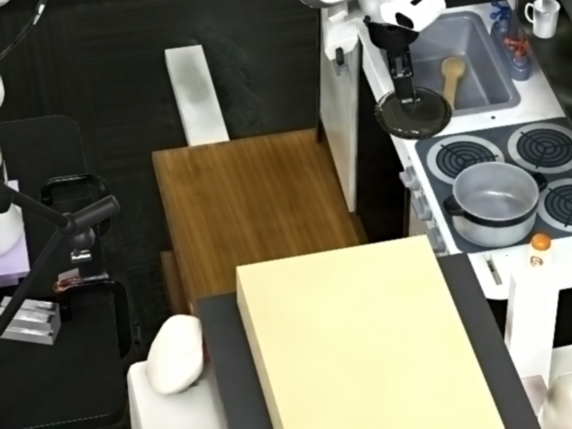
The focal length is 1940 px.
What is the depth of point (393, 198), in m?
3.474
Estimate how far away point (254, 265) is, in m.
2.042
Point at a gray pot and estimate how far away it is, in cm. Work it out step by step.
Location: (490, 194)
Opposite edges: (453, 187), (535, 217)
Size in pixels = sqrt((535 - 453)^2 + (217 - 187)^2) = 87 px
Actual size: about 12.5 cm
Depth = focal length * actual size / size in pixels = 1940 * 12.5 / 87 = 278.7 cm
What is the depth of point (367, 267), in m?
2.049
